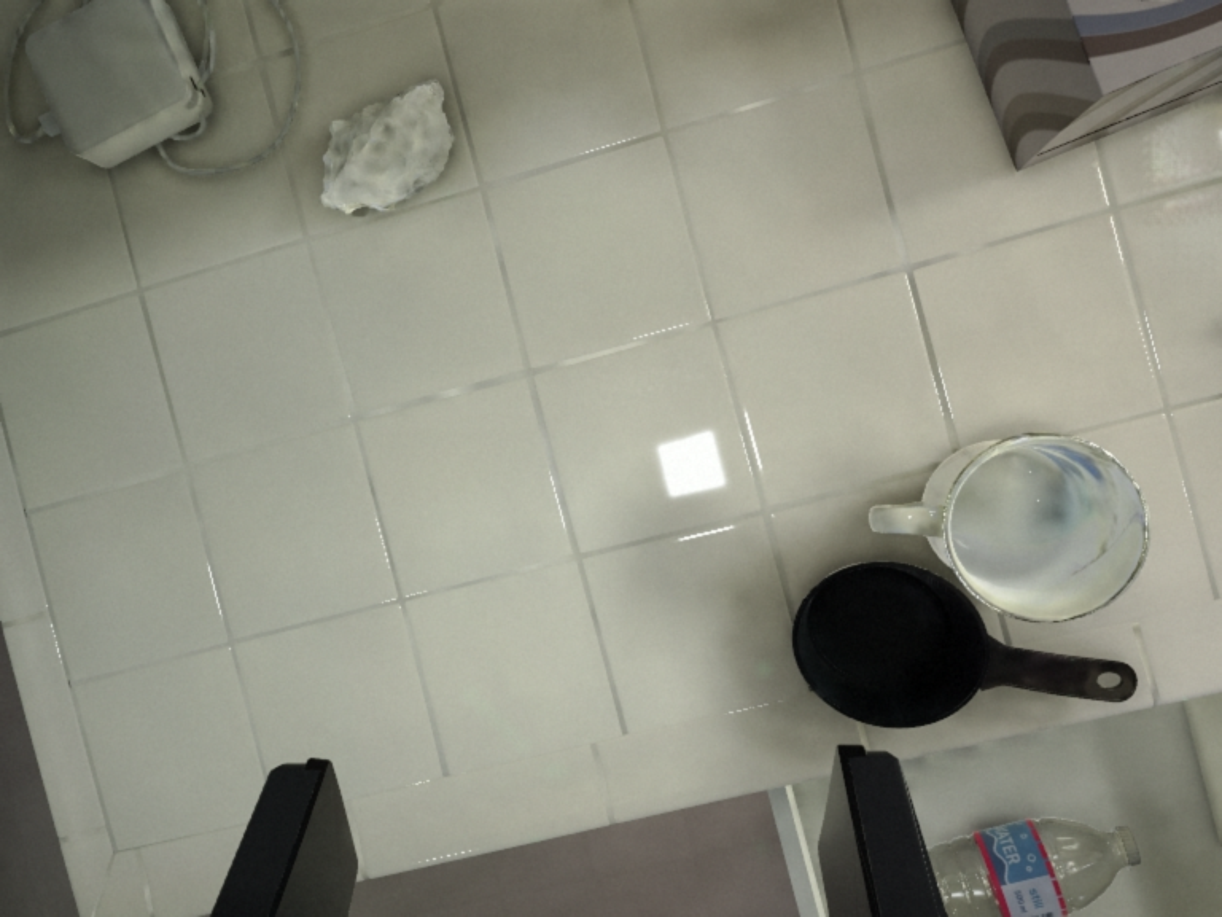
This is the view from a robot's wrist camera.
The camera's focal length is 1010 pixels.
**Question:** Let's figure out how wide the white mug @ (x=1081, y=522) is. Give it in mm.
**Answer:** About 107 mm across.

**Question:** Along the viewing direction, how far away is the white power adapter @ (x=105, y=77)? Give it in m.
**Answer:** I'd say 0.582 m.

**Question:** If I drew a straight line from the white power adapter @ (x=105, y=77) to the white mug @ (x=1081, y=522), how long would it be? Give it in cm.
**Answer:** I'd say 59.2 cm.

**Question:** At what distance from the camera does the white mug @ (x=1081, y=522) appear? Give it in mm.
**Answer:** 525 mm from the camera.

